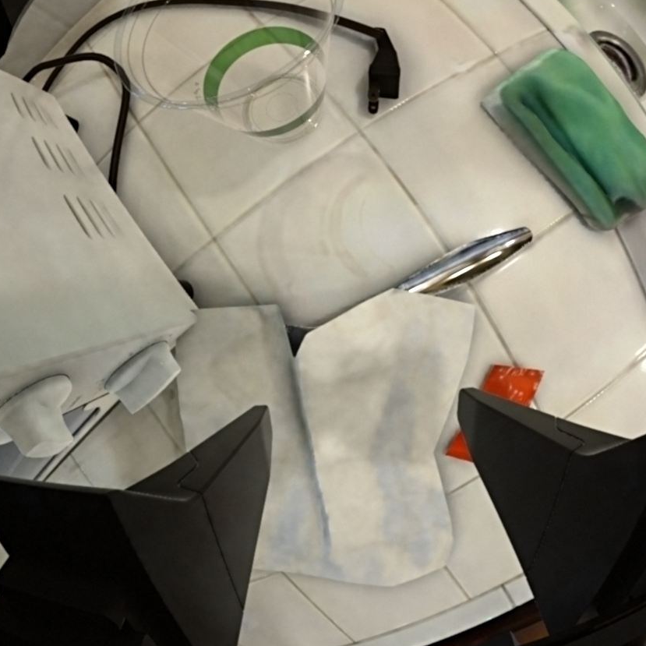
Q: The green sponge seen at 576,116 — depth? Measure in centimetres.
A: 17.8 cm
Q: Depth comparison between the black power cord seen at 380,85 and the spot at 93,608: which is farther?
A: the black power cord seen at 380,85
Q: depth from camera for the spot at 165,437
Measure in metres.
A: 0.253 m
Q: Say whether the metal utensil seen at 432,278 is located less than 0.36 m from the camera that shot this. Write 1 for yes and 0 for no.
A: 1
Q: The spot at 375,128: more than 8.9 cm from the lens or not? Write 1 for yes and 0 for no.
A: 1
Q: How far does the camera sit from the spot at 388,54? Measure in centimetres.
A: 18.5 cm
